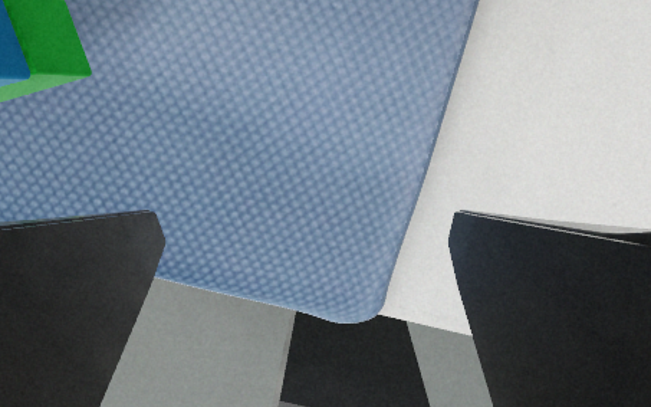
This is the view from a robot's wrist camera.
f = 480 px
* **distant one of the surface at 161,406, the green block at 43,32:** the surface at 161,406
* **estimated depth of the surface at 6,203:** 27 centimetres
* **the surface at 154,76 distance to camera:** 25 centimetres
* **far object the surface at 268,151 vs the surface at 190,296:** the surface at 190,296
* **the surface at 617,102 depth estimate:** 27 centimetres
